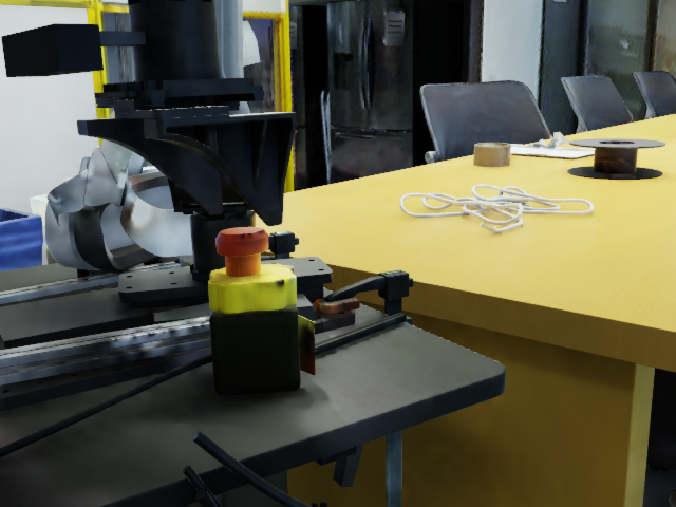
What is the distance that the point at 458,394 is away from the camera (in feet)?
1.918

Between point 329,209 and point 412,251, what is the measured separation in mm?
335

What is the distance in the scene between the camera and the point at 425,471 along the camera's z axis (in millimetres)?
1014

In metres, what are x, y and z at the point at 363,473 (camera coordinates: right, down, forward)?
(0.037, 0.316, 1.088)

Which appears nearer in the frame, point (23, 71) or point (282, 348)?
point (23, 71)

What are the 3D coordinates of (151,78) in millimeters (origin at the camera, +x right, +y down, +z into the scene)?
(-120, -112, 487)

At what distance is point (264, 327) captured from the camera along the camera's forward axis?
56.1 centimetres

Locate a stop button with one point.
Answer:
(281, 337)

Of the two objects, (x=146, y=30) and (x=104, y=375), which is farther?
(x=104, y=375)

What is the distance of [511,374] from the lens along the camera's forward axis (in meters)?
0.900

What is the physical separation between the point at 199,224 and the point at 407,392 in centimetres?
25.1

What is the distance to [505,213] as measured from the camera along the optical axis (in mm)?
1226

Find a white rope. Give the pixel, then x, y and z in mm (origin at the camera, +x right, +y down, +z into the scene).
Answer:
(552, 211), at (350, -68, 1233)

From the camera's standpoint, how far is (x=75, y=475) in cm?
46.9

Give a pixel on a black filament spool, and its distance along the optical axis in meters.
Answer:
(620, 161), 1.628 meters

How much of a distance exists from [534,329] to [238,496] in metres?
0.367

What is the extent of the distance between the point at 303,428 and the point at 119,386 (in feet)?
0.549

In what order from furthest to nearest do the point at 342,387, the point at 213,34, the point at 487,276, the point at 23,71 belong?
the point at 487,276 → the point at 342,387 → the point at 213,34 → the point at 23,71

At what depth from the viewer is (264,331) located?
0.561 m

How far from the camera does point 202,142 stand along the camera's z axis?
471 millimetres
